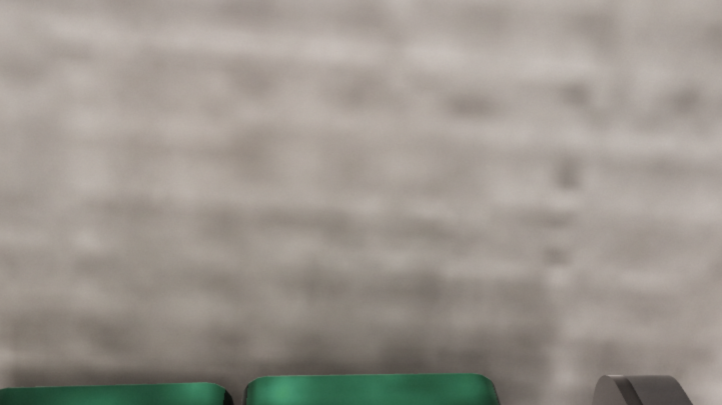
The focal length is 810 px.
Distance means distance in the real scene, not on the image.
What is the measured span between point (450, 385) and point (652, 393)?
0.021 meters

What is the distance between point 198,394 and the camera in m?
0.089

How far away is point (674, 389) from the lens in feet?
0.283

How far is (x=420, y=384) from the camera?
9.1cm

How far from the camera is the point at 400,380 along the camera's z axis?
0.091 meters

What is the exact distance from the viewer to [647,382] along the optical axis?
0.286 ft

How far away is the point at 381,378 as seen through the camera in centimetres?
9.1

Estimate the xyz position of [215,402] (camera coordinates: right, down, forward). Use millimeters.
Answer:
(-16, 22, 89)

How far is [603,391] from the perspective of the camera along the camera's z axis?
0.090 meters

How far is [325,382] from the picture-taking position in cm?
9.1

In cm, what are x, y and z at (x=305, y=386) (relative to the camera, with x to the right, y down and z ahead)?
(-0.6, 2.0, 9.0)

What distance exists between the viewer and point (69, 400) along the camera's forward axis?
0.088 meters

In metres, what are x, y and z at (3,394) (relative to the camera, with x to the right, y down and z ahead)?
(-0.040, 0.022, 0.089)
